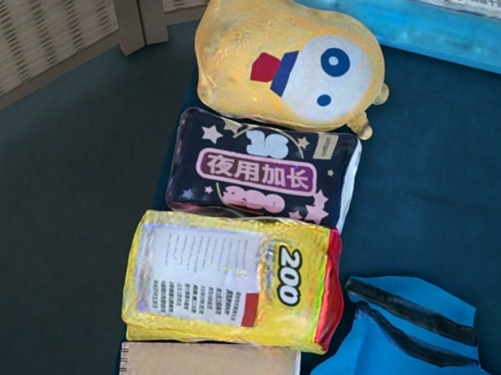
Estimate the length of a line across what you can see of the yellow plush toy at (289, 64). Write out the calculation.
True size ≈ 16.6 cm
Edges: (194, 45), (385, 83)
Size in the image = √((385 − 194)² + (83 − 45)²) = 195 px
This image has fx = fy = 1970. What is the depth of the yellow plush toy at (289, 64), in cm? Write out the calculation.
Distance from the camera = focal length × true size ÷ size in the image = 1970 × 16.6 ÷ 195 = 167.7 cm
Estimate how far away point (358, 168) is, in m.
1.71
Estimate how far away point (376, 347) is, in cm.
164.3
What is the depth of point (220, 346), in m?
1.65
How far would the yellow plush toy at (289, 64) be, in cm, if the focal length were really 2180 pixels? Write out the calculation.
Distance from the camera = focal length × true size ÷ size in the image = 2180 × 16.6 ÷ 195 = 185.6 cm
